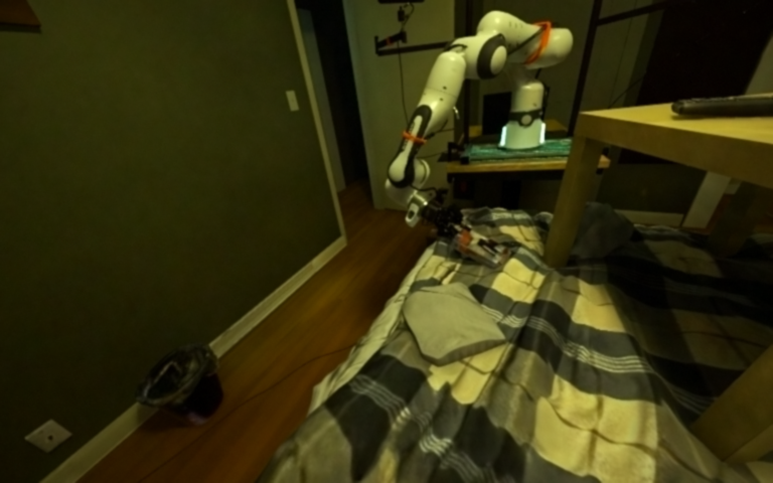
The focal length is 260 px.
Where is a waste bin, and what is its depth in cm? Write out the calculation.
Position in the image: (173, 384)
Endpoints: (160, 360), (214, 414)
Span in the image = sqrt((214 - 160)^2 + (414 - 360)^2) = 76 px
Real span ≈ 33.9 cm
Distance from the camera = focal length * real span / span in the image = 260 * 33.9 / 76 = 116.0 cm
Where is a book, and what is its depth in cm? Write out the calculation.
Position in the image: (491, 258)
Endpoints: (456, 235), (505, 261)
Span in the image = sqrt((505 - 456)^2 + (261 - 235)^2) = 55 px
Real span ≈ 16.5 cm
Distance from the camera = focal length * real span / span in the image = 260 * 16.5 / 55 = 78.0 cm
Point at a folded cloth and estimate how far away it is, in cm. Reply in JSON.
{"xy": [449, 326], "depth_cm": 57.2}
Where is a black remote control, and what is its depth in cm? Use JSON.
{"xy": [738, 104], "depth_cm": 43.7}
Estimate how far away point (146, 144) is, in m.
1.109
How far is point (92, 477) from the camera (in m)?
1.045
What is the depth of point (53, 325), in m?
0.955
